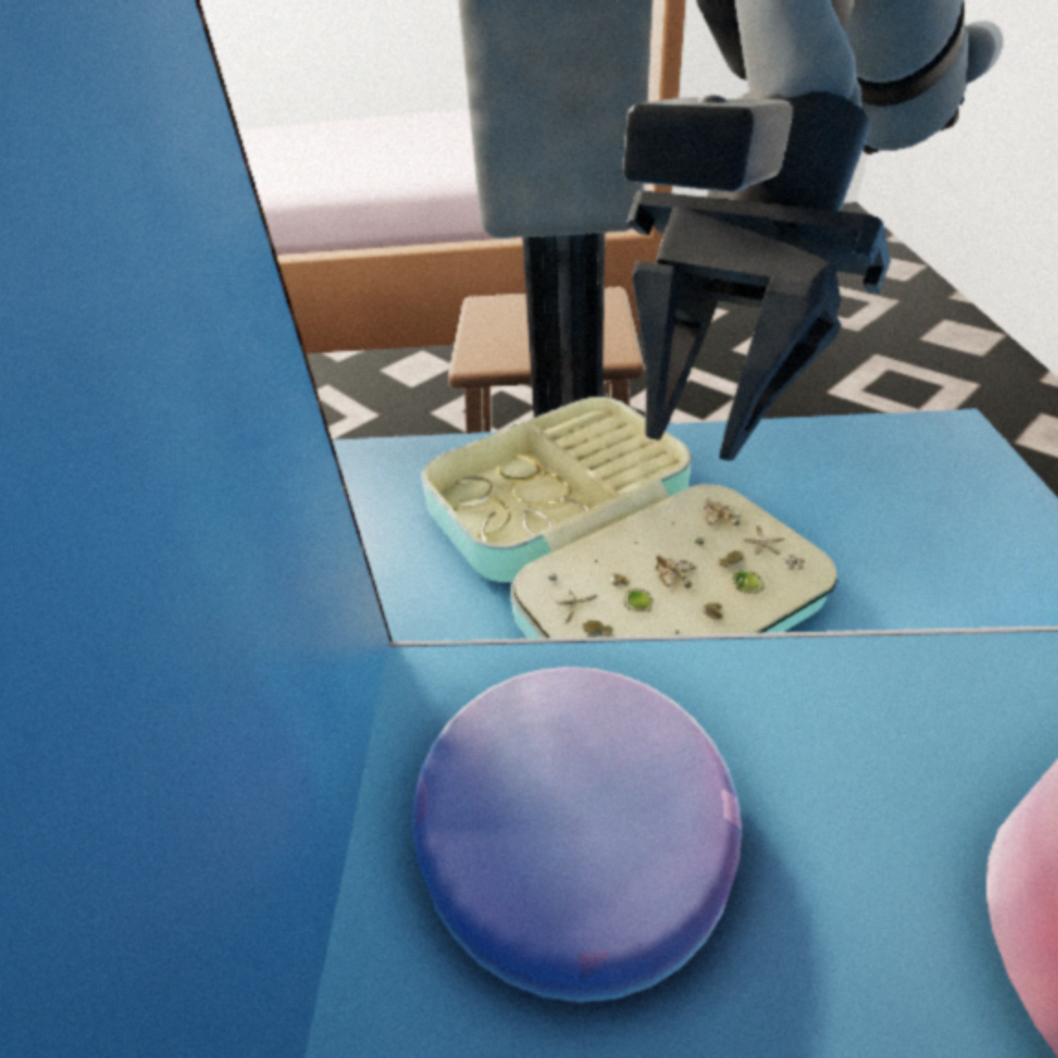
**How far into the scene is the round purple container at (636, 864), counting from the camera? I need it in centimeters.**
6.8

**Ignore everything else; how wide is the round purple container at (636, 864)? I need it in centimeters.**
3.5

